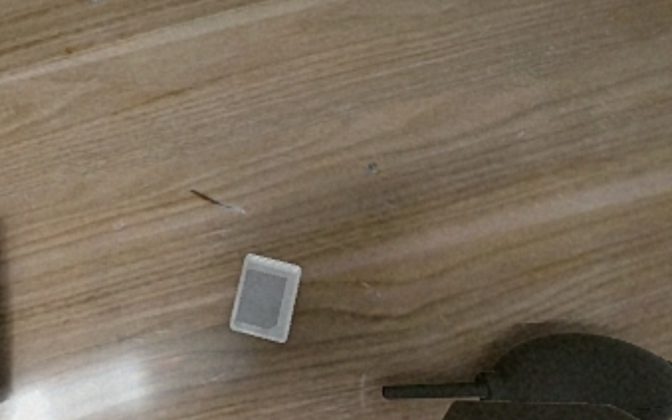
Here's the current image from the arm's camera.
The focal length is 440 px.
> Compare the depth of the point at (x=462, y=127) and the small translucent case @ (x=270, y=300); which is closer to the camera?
small translucent case @ (x=270, y=300)
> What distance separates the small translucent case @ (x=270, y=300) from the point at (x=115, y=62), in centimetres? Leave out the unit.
18.6
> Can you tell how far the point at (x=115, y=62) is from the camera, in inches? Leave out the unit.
10.4
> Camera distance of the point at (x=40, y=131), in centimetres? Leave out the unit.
23.9
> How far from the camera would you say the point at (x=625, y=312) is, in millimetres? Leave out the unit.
335
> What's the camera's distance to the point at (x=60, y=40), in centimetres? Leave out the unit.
25.5
